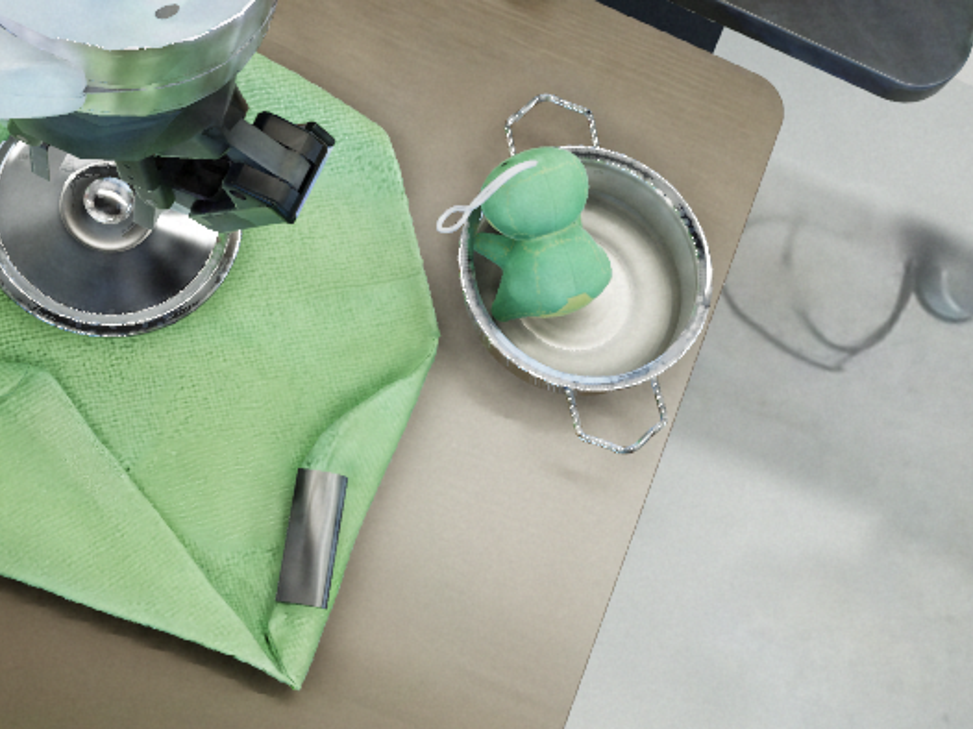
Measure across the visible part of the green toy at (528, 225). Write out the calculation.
Actual size ≈ 6.1 cm
Endpoints: (493, 170), (581, 308)
Apparent size = sqrt((581 - 493)^2 + (308 - 170)^2) = 164 px
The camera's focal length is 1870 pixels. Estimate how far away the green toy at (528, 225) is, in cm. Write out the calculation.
Distance = focal length * actual size / apparent size = 1870 * 6.1 / 164 = 69.6 cm
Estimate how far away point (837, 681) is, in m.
1.47
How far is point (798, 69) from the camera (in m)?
1.62
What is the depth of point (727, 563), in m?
1.48
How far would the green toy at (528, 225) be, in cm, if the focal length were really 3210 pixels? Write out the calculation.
Distance = focal length * actual size / apparent size = 3210 * 6.1 / 164 = 119.4 cm
